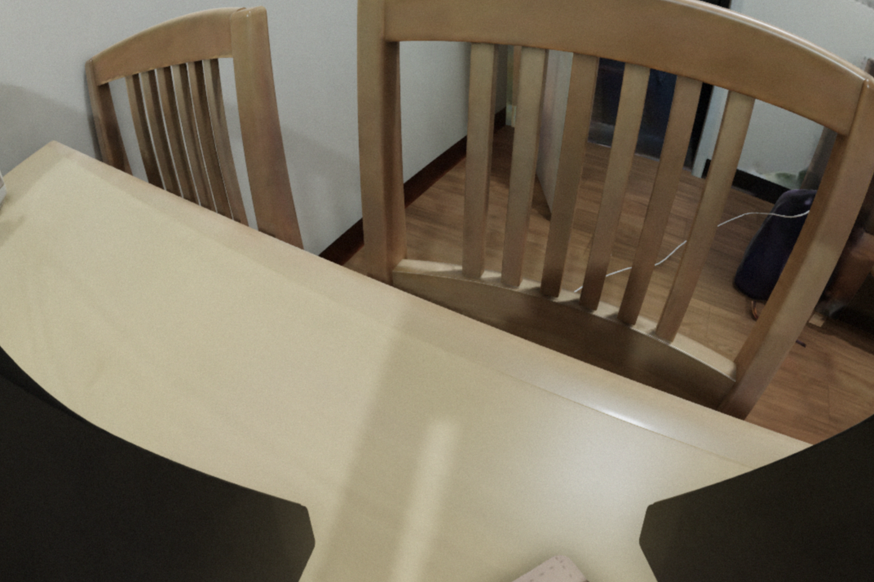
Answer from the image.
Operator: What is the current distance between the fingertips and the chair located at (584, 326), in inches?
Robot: 15.8
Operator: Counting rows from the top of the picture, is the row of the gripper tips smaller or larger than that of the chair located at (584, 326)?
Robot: larger
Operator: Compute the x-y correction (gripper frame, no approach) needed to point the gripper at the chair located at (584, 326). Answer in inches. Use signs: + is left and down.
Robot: [-4.8, 1.9]
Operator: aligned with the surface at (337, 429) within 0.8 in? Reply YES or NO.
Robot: NO
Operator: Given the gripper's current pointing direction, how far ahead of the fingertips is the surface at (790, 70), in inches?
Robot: 7.2
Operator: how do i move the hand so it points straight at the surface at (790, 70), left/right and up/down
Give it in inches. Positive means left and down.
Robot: [-9.4, -7.6]
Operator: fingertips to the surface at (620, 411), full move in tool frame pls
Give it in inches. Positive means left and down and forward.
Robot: [-1.9, -0.1, 2.2]
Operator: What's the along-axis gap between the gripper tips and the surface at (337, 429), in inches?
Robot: 2.1
